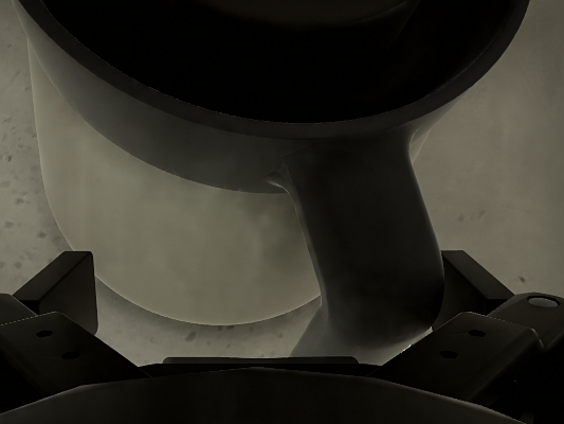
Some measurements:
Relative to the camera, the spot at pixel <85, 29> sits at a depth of 15 cm.
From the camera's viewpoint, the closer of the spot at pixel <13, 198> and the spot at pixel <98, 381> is the spot at pixel <98, 381>.
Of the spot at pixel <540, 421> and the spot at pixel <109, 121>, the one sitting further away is the spot at pixel <109, 121>.
